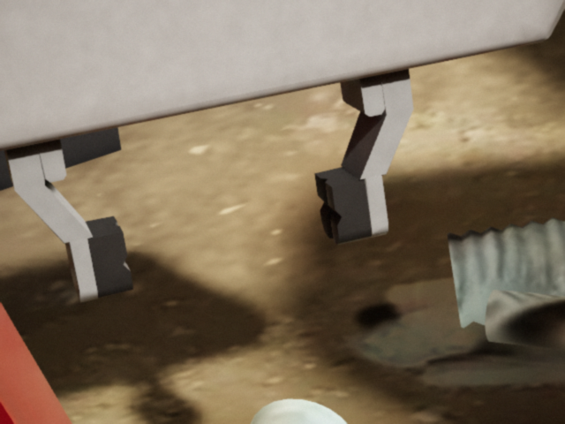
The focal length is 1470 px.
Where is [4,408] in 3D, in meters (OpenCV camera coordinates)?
(-0.032, 0.023, 0.171)

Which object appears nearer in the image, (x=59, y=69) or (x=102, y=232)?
(x=59, y=69)

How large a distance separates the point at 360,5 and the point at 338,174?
0.173 ft

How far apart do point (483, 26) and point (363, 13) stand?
0.033 m

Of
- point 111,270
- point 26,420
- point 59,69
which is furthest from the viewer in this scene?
point 111,270

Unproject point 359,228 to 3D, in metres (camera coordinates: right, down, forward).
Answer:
(0.021, 0.004, 0.401)

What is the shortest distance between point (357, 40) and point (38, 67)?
0.082m

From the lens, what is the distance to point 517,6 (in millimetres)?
387

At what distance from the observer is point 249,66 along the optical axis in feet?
1.224

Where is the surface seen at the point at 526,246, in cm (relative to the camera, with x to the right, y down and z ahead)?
(8.8, 1.3, 53.0)

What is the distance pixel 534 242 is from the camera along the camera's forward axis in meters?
0.529

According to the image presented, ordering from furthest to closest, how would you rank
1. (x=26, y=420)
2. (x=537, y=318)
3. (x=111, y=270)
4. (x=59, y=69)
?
(x=537, y=318) > (x=111, y=270) > (x=59, y=69) > (x=26, y=420)

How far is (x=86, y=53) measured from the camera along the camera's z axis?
0.362 metres

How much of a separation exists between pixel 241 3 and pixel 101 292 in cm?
8.5

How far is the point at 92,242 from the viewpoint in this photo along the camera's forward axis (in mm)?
384

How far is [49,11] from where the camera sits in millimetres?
358

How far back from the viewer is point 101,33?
362 millimetres

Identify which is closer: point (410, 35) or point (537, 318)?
point (410, 35)

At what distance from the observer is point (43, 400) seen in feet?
0.696

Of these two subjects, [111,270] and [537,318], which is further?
[537,318]

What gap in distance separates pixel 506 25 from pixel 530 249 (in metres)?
0.157

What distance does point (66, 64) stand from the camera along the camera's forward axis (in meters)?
0.362
